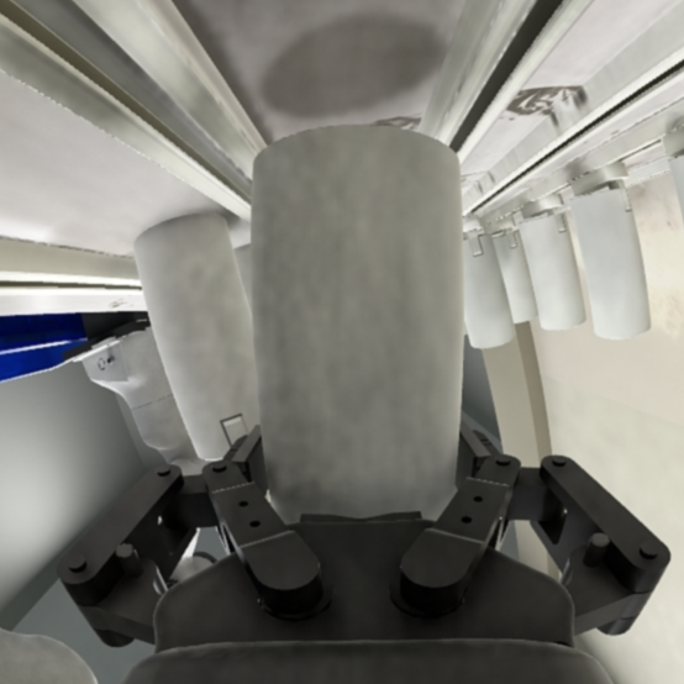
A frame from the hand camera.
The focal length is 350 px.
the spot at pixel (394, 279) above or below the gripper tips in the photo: above
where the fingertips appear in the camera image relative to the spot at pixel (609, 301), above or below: below
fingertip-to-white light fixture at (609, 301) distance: 13.0 in
